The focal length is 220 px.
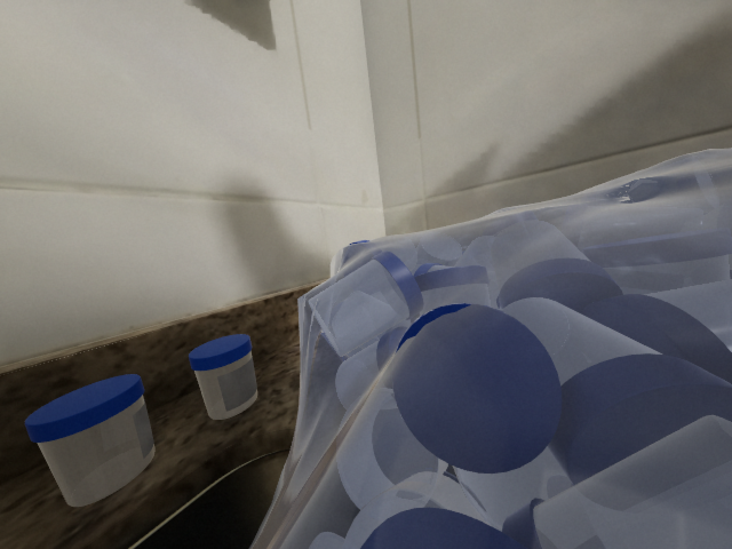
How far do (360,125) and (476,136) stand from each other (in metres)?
0.230

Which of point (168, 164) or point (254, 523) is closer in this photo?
point (254, 523)

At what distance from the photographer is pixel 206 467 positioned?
0.147 metres

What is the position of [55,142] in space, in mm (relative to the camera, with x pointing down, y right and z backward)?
(-107, -251, -180)

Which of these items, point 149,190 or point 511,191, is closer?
point 149,190

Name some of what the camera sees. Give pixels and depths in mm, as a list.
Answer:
- labeled blue-lidded cup (215, 387): 178 mm

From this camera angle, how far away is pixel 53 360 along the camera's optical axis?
165mm

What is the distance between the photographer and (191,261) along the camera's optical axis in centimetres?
24.7

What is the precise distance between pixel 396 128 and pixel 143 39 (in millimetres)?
384

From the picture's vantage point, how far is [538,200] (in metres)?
0.346

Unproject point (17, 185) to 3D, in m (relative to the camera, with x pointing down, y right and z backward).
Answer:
(-0.066, -0.261, -0.167)

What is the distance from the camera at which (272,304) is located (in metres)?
0.295

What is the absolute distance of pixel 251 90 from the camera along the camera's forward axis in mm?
296

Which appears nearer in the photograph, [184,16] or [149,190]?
[149,190]

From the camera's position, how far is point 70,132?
0.185m

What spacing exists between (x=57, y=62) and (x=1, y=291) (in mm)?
186

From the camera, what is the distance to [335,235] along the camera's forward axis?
41.2 centimetres

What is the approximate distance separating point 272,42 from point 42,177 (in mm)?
317
